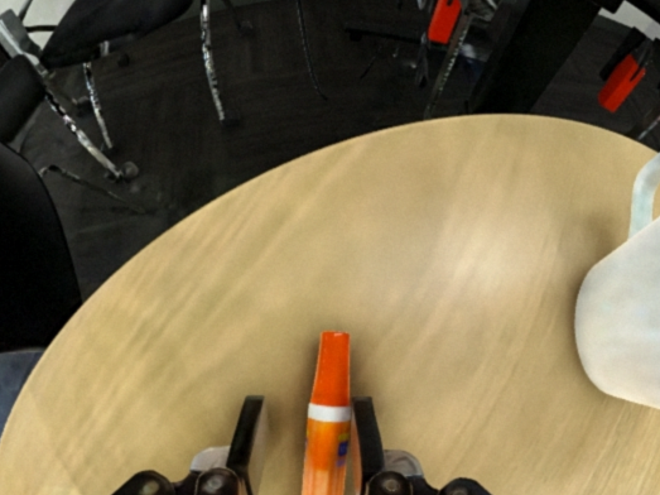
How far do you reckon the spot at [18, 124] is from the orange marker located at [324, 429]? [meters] 0.872 meters
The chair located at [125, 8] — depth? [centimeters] 57.9 centimeters
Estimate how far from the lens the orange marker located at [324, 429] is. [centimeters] 10.7 centimeters
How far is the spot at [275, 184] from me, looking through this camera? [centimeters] 15.4 centimeters
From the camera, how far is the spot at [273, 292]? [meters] 0.138 meters
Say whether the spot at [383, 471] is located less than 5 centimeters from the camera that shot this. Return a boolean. False
